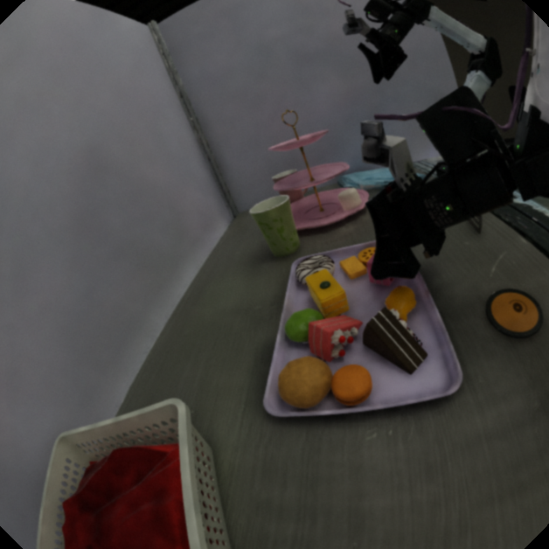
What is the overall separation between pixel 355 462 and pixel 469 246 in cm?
36.8

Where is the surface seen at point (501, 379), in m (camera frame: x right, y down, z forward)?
(0.222, 0.103, 0.165)

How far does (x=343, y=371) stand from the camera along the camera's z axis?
0.234m

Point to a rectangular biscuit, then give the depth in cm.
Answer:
(351, 264), 40.1 cm

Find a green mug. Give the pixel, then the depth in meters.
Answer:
(276,232), 0.501 meters

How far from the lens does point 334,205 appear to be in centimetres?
67.9

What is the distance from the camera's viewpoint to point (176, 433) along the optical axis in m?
0.220

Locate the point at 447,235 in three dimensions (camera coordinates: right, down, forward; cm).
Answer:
(31.2, -7.1, 38.6)

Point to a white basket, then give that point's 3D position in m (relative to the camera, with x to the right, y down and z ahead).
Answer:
[135, 421], at (-0.143, 0.152, 0.206)

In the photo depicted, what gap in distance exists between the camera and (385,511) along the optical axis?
124mm

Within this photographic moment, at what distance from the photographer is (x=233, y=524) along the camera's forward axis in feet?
0.486

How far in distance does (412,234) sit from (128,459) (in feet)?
1.505

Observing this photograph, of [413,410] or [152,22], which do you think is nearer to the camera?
[413,410]

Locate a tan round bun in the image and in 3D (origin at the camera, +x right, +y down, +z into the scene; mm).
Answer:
(311, 375), at (36, 98, 234)

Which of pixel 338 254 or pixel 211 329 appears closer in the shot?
pixel 211 329

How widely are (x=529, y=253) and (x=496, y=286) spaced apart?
114mm

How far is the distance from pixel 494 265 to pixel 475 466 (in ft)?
0.941

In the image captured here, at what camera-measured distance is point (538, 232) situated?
277mm

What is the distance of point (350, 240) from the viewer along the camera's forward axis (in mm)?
494

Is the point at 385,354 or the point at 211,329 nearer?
the point at 385,354

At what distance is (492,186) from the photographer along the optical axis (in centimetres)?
16.5
